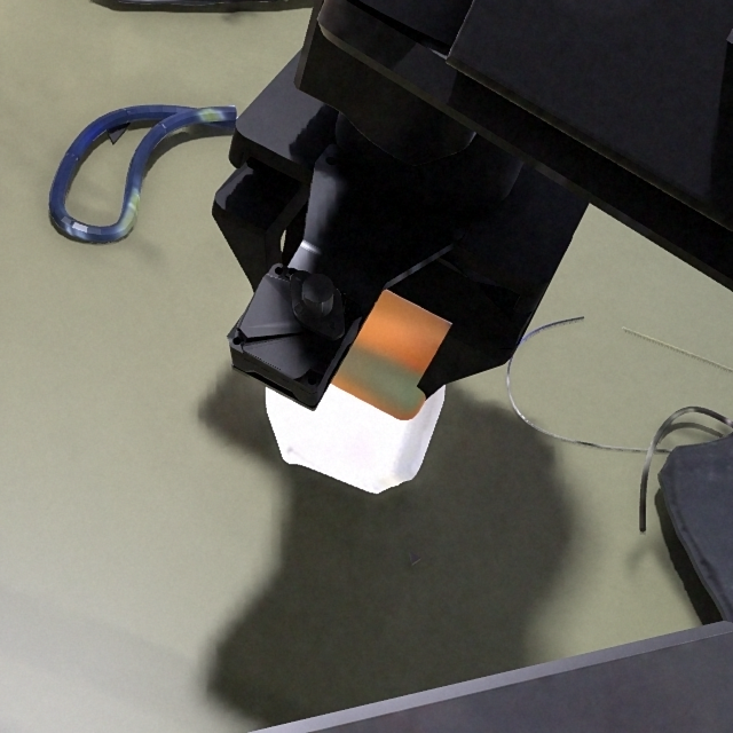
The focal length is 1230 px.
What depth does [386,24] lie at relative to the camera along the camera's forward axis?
0.25 m

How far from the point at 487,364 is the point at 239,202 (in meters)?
0.09

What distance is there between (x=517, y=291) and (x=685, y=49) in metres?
0.15

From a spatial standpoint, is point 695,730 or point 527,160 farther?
point 527,160

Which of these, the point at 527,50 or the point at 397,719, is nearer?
the point at 397,719

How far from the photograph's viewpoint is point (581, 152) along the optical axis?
0.22 meters

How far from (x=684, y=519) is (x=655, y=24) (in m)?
0.27

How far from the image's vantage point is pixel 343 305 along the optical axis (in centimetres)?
30.3

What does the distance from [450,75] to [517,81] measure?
0.02 metres

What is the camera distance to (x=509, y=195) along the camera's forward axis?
367mm

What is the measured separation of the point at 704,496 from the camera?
0.45 metres

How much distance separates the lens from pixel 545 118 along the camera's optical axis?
0.22 m

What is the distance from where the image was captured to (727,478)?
1.527ft

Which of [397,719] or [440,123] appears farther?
[440,123]

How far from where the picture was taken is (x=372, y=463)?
1.405ft

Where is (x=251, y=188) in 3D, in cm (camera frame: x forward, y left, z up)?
(38.3, 3.6, 5.5)

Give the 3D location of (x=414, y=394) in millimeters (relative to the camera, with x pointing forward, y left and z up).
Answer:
(422, -16, -10)
